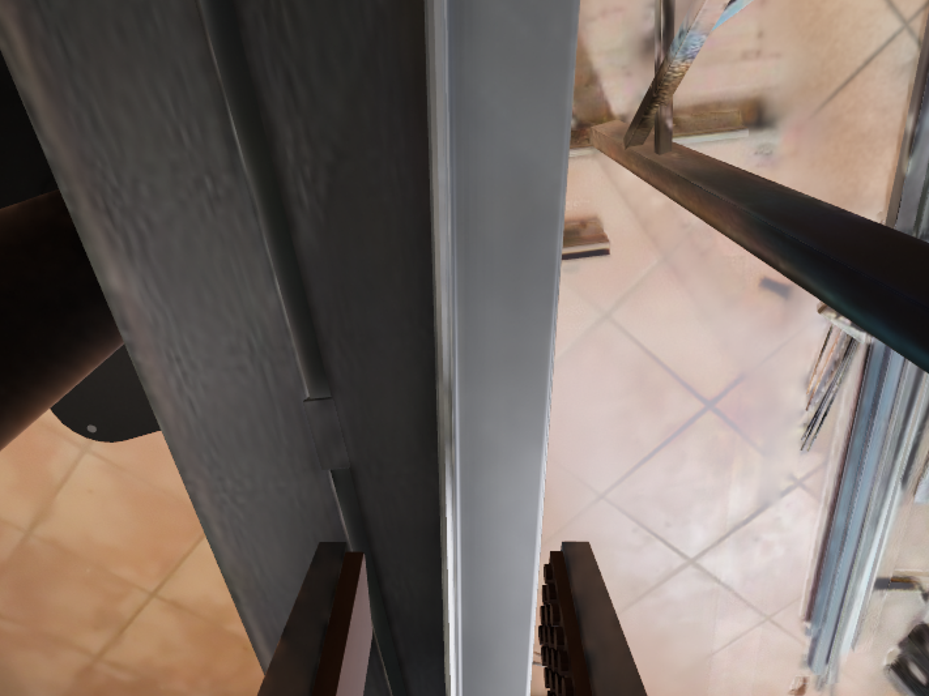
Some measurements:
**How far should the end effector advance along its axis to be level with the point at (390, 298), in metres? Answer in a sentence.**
The approach depth from the fingertips to the point at (390, 298) is about 0.033 m.

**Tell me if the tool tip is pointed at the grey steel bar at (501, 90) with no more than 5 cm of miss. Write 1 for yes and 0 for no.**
0

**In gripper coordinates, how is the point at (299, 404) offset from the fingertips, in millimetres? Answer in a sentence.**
The TCP reaches the point at (299, 404) after a tool-frame translation of 31 mm left, 19 mm up and 32 mm forward.

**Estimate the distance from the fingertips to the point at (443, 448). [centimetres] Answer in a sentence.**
The point at (443, 448) lies roughly 2.6 cm from the fingertips.

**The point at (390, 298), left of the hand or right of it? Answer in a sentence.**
To grasp the point at (390, 298), the jaws have to slide left.

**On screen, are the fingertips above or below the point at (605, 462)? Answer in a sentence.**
In the picture, the fingertips are below the point at (605, 462).

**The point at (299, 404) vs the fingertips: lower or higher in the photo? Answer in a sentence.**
The point at (299, 404) is higher in the photo.

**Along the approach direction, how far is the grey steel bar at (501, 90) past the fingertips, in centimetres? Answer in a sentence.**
In the gripper's forward direction, the gap from the tips to the grey steel bar at (501, 90) measures 2.9 cm.

